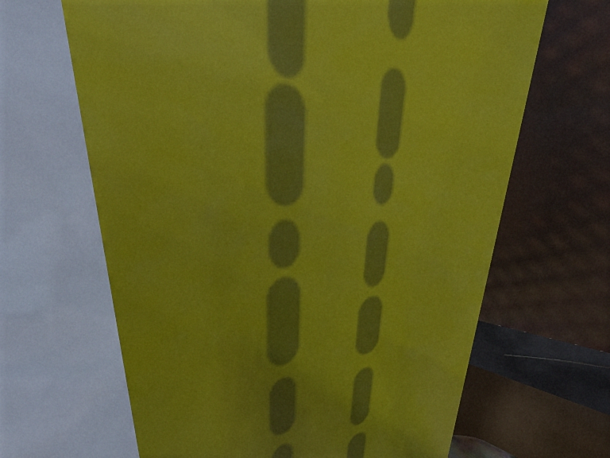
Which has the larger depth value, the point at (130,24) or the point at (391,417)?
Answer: The point at (391,417).
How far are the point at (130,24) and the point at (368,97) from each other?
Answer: 21 mm.
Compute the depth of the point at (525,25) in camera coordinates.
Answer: 32 mm.
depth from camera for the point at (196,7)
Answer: 18 mm.
